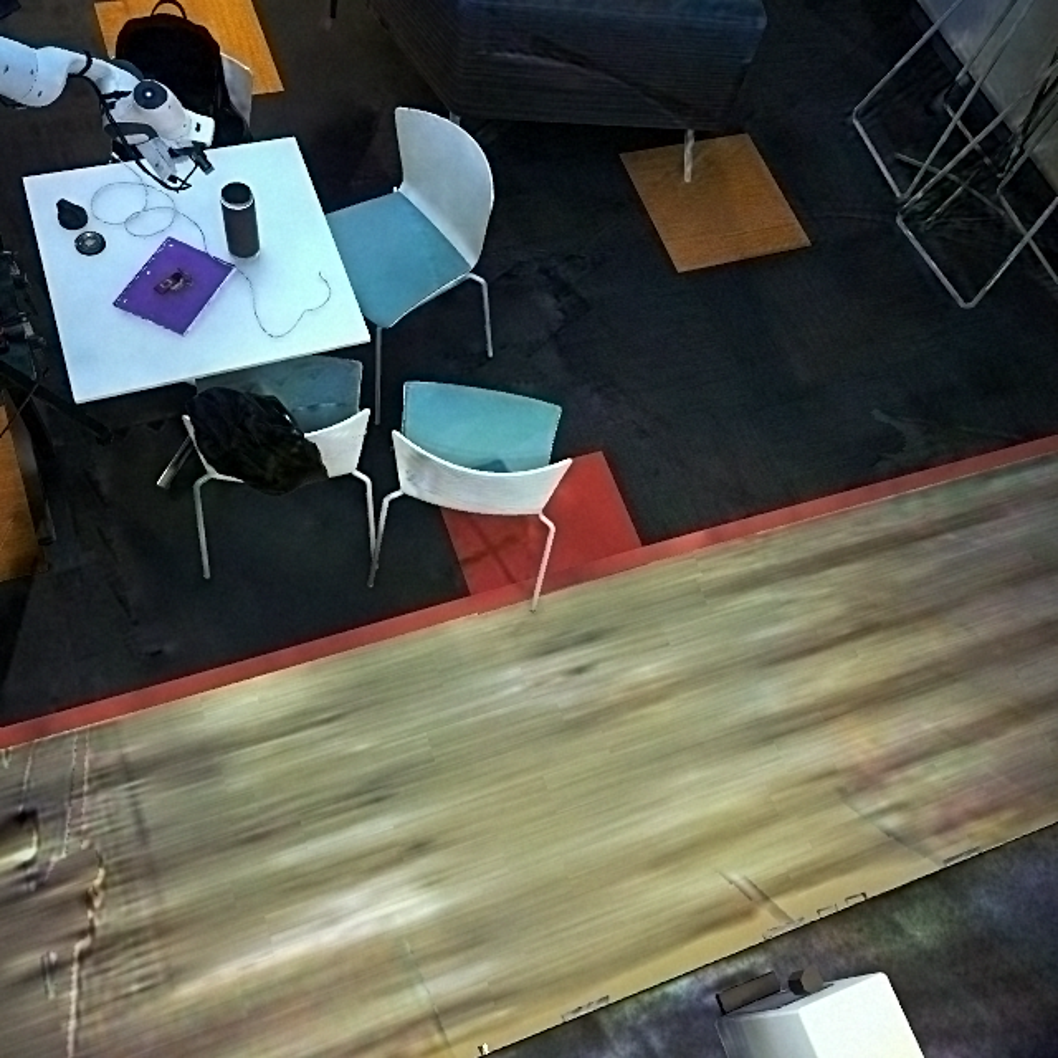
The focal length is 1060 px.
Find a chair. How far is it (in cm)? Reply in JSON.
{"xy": [503, 437], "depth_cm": 305.1}
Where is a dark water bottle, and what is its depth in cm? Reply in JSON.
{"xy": [242, 200], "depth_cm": 277.5}
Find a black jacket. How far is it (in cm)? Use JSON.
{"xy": [257, 455], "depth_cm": 248.3}
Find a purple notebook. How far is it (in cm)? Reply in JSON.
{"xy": [171, 309], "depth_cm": 275.5}
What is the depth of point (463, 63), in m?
3.690
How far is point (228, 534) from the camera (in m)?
3.301
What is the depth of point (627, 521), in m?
3.547
